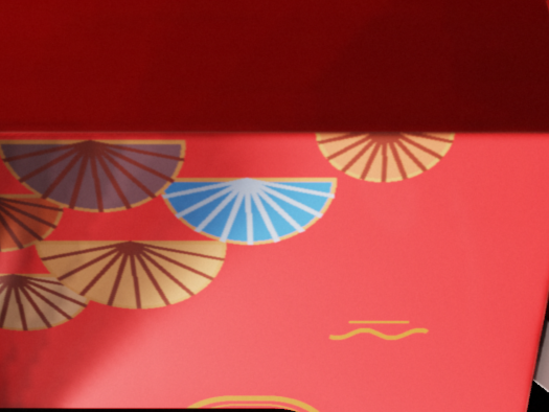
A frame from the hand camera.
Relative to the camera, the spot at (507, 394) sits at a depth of 6.9in.
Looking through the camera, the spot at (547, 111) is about 5.7in away.
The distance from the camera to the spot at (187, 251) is 6.2in.
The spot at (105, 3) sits 6.4in from the camera.
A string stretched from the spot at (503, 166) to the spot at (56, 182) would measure 2.0in.
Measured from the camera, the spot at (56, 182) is 5.9in away.
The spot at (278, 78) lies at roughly 5.9in from the camera.
